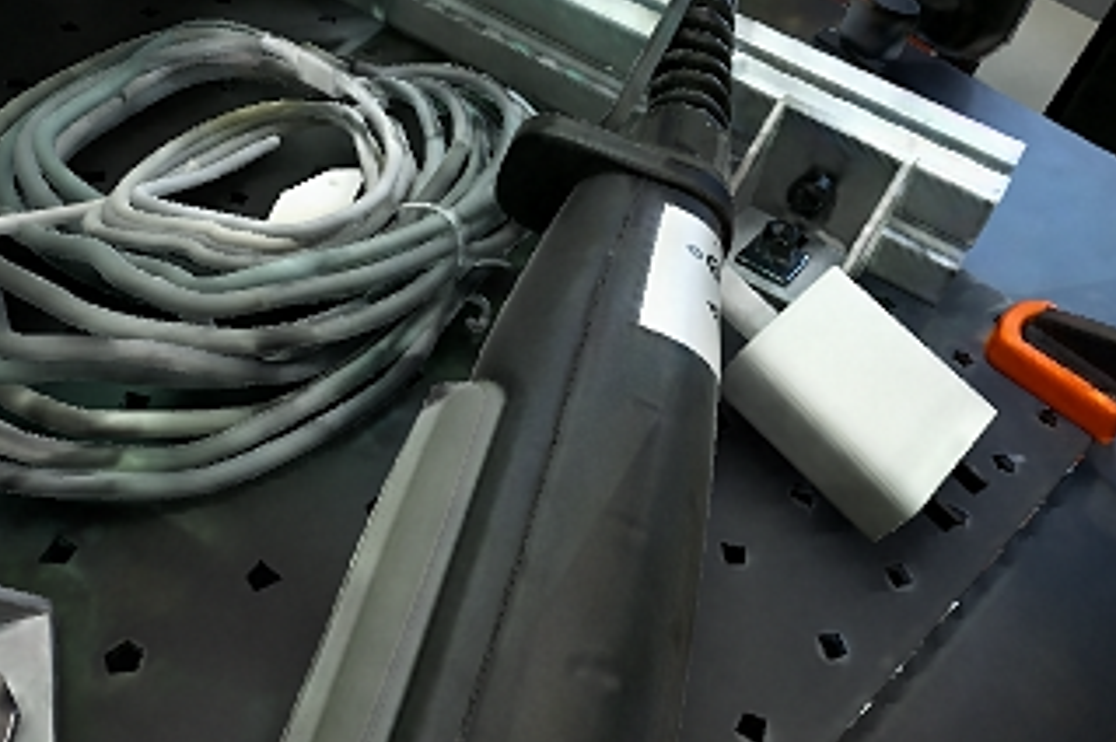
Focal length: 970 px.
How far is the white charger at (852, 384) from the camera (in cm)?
21.9
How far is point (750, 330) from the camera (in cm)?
22.0
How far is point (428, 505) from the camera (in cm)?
14.5
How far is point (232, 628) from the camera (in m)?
0.17
